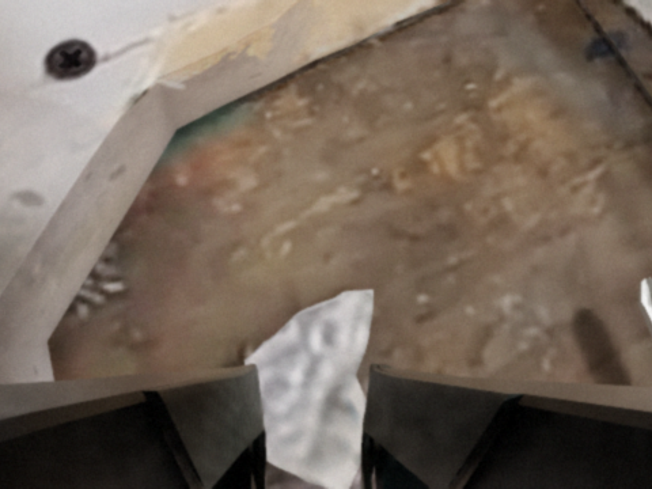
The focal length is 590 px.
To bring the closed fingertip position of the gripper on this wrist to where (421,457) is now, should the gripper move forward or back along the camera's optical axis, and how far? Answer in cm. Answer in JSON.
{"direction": "back", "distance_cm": 4.0}

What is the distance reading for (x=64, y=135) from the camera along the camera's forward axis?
0.299 ft

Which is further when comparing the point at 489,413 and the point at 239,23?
the point at 239,23

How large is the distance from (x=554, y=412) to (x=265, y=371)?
0.215ft

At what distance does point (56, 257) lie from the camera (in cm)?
9.4

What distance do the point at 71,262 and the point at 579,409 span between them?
0.302ft

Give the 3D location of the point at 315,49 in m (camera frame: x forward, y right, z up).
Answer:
(0.129, -0.002, 0.043)

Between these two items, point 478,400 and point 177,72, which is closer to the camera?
point 478,400

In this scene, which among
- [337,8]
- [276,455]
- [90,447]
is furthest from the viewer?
[337,8]

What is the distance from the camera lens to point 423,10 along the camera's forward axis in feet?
0.454

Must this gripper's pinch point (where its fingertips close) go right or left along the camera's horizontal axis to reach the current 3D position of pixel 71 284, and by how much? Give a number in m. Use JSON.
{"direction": "left", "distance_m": 0.044}

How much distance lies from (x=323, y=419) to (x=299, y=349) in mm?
11

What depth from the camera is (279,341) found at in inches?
3.63

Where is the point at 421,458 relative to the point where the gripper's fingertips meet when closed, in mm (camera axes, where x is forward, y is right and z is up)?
(-40, 11, 6)

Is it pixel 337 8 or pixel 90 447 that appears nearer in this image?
pixel 90 447

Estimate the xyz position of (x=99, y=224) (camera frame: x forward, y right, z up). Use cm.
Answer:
(10.7, -4.2, 0.4)

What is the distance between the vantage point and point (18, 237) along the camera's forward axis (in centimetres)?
8.5

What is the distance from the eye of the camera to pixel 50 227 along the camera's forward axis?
0.087 meters

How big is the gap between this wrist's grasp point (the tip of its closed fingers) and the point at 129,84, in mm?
60

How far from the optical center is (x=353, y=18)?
12.6cm

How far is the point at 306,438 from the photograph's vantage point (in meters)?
0.090

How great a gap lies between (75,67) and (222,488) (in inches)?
2.77

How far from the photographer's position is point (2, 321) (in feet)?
0.280

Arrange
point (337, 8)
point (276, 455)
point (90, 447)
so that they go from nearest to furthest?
point (90, 447)
point (276, 455)
point (337, 8)

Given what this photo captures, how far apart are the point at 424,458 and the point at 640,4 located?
0.390 feet

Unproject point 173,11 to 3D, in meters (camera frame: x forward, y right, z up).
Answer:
(0.102, -0.027, 0.041)

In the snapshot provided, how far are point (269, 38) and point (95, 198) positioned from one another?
0.043 meters
